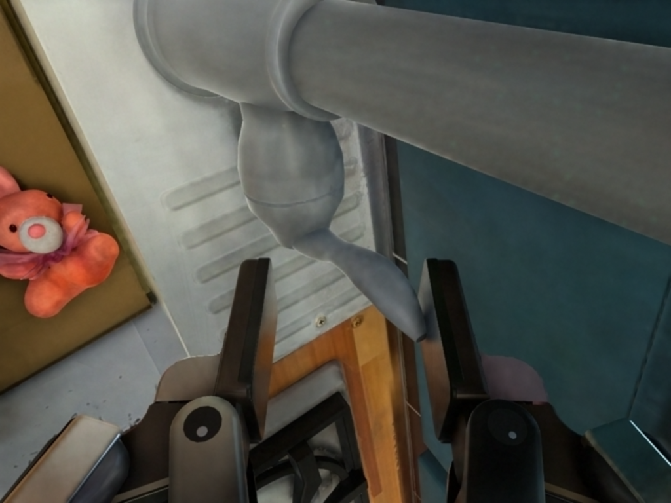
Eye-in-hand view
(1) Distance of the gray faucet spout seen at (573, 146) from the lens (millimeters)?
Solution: About 56mm from the camera.
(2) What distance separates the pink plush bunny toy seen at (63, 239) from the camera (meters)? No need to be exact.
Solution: It's roughly 0.23m from the lens.
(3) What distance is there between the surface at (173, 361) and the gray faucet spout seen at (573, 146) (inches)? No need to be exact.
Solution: About 10in.
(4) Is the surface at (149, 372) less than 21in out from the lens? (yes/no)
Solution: yes
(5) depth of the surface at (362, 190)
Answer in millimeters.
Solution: I'd estimate 235mm.
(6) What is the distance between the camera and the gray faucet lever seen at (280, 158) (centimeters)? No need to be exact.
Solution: It's about 13cm away.
